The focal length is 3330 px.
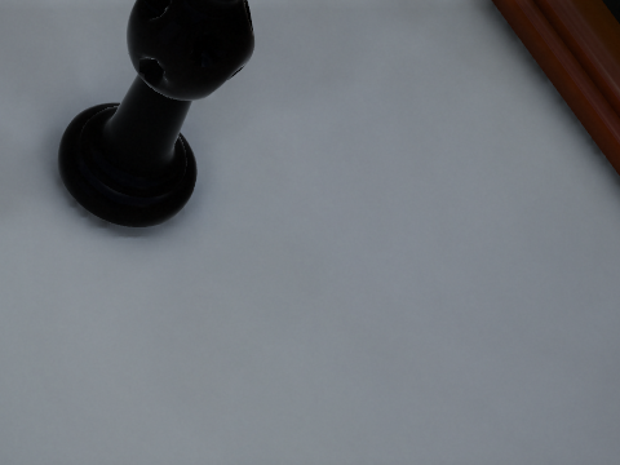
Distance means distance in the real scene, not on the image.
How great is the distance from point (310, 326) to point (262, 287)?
1.3 centimetres

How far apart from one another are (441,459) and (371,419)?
0.016 meters

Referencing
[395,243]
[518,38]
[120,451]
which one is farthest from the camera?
[518,38]

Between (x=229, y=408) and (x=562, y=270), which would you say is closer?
(x=229, y=408)

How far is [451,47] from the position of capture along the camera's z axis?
0.754 metres

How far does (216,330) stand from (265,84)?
0.070m

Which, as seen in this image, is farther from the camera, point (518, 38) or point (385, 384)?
point (518, 38)

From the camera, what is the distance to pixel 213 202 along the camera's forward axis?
0.703 m

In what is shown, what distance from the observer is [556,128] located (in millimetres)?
750

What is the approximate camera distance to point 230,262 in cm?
69.5

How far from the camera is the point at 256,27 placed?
0.737 m

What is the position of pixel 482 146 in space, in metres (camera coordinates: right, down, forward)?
(0.038, -0.019, 0.739)

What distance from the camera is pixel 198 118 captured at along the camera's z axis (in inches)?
28.18

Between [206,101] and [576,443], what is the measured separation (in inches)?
4.28

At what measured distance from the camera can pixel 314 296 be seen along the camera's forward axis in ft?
2.288

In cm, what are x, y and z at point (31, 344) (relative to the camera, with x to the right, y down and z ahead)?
(-5.6, 2.2, 66.5)

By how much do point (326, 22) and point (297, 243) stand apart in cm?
6.5

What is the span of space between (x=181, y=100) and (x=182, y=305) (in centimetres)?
4.6

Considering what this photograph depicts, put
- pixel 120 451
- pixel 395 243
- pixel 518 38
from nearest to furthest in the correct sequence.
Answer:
pixel 120 451
pixel 395 243
pixel 518 38

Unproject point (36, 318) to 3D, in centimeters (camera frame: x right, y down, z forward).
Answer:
(-5.5, 1.7, 66.9)

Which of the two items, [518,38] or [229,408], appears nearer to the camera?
[229,408]

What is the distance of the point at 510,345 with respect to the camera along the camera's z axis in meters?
0.708

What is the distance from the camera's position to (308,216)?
71.0 cm
